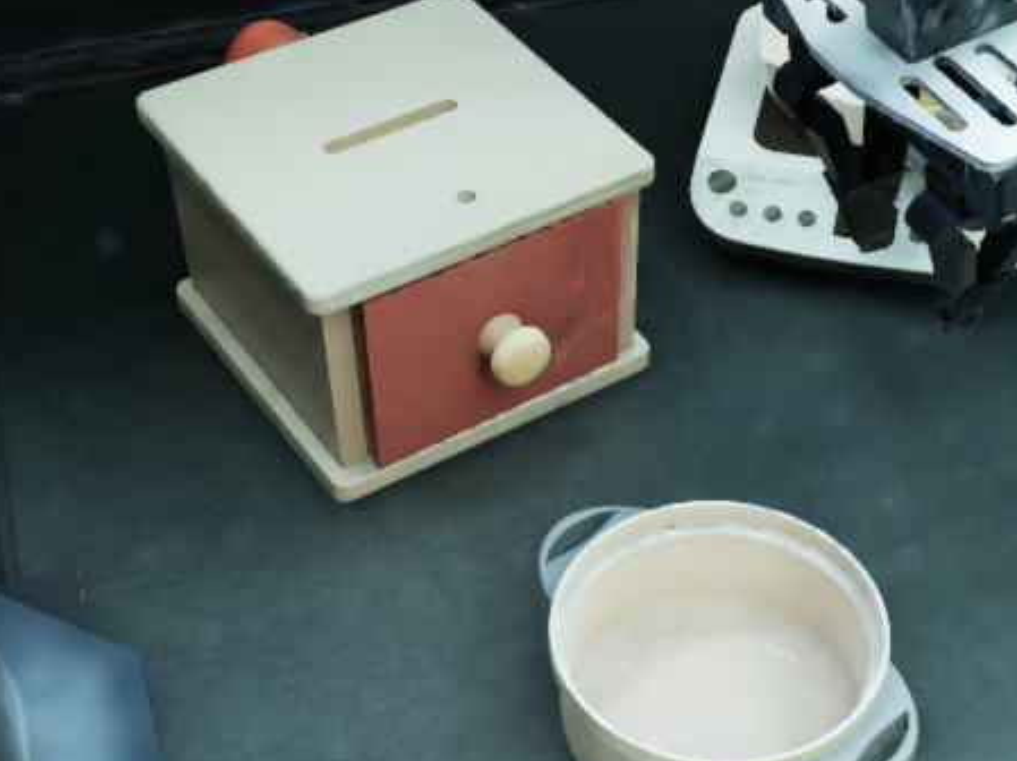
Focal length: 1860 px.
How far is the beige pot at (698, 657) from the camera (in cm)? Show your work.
Real span: about 11.4 cm
Edges: (559, 696), (889, 627)
Apparent span = sqrt((889 - 559)^2 + (696 - 627)^2) = 337 px
Distance from the camera = focal length * real span / apparent span = 1860 * 11.4 / 337 = 62.9 cm
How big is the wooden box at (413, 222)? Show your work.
Real span: about 18.0 cm
Edges: (347, 25), (486, 441)
Apparent span = sqrt((486 - 347)^2 + (441 - 25)^2) = 439 px
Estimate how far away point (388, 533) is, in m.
0.716
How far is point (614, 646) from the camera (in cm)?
67.4
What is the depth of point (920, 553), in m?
0.719
